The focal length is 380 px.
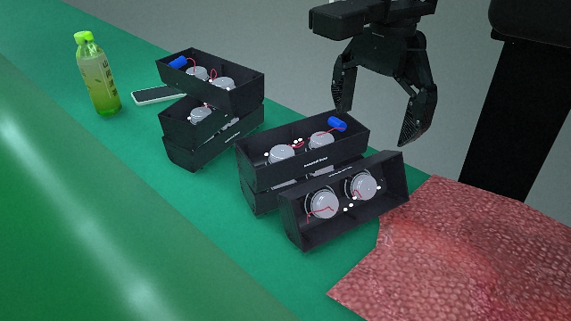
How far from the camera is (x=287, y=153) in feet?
2.113

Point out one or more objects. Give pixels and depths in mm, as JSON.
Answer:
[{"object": "green tea bottle", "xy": [95, 68], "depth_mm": 876}, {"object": "black speaker housing", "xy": [374, 181], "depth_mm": 650}]

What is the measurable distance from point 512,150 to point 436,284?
0.456 m

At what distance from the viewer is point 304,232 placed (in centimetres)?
63.6

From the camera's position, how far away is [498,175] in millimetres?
874

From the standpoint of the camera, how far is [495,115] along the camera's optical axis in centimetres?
81.2

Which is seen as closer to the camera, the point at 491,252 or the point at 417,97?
the point at 417,97

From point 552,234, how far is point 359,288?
32.6cm

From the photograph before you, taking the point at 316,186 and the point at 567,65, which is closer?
the point at 316,186

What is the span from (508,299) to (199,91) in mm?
599

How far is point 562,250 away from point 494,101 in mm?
344

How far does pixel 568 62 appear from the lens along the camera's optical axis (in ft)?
2.245

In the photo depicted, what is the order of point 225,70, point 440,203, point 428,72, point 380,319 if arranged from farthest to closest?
point 225,70 > point 440,203 > point 380,319 > point 428,72

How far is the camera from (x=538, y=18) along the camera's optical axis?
552 millimetres

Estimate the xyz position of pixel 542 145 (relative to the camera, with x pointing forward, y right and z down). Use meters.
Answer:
(0.782, 0.527, -0.030)

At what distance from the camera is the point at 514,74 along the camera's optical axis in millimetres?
750

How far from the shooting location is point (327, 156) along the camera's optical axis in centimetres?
64.8

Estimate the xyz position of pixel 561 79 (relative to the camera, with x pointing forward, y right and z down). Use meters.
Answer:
(0.704, 0.511, -0.149)
